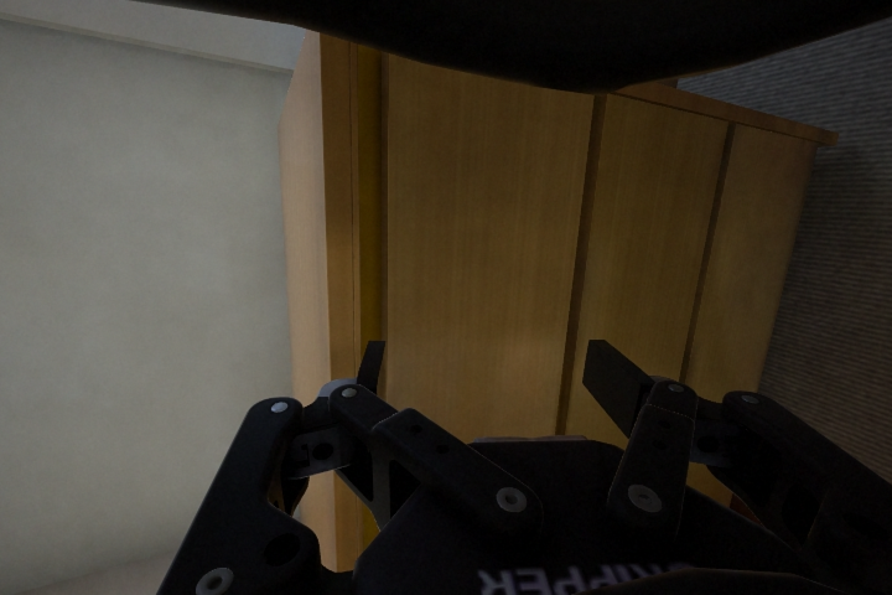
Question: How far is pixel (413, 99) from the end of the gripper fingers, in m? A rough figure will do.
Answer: 0.21 m

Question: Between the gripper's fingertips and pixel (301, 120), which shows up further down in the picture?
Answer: the gripper's fingertips

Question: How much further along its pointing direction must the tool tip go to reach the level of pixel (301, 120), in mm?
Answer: 245 mm

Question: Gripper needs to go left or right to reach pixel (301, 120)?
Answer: left

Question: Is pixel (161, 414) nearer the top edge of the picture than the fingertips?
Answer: no

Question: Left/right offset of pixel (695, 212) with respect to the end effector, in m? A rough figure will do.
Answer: 0.31 m right

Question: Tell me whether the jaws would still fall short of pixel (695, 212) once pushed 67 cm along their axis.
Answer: no

